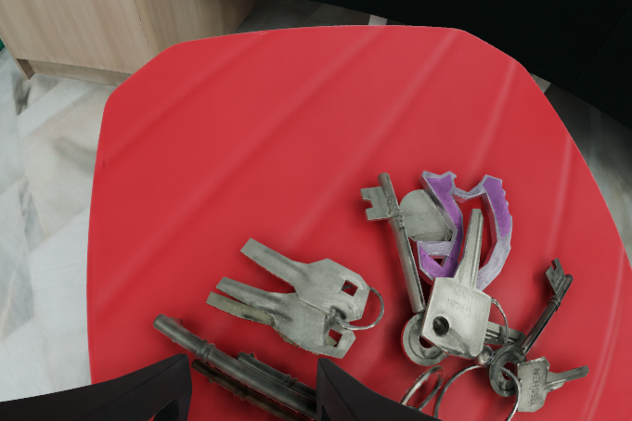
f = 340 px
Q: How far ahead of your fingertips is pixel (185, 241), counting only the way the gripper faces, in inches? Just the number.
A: 1.5
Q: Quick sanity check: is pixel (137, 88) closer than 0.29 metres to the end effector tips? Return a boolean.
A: True
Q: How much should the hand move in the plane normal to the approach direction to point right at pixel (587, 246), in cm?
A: 16.6 to the right, 2.3 up
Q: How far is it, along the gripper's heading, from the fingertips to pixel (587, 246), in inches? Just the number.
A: 1.5
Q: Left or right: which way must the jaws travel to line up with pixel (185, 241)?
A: left
